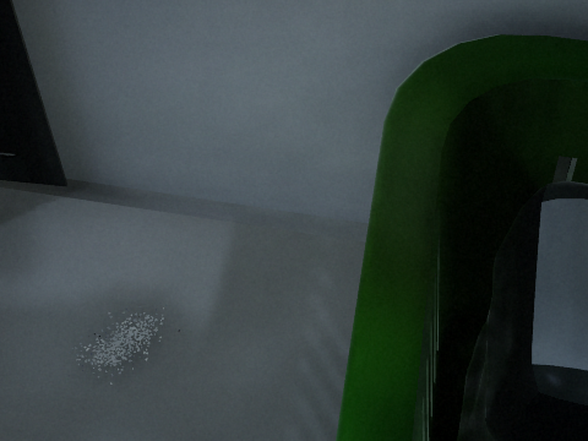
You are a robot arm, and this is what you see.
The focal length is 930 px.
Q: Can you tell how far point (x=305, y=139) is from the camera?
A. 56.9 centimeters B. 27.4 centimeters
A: B
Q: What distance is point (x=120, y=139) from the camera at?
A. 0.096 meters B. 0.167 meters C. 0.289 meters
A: C
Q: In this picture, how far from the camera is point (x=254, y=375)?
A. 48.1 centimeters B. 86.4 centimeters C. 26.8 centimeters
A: C
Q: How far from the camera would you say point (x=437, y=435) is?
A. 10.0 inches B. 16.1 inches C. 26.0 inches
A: A
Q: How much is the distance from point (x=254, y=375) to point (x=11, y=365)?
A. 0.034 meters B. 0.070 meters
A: B
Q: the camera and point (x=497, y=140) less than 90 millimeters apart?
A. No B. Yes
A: A
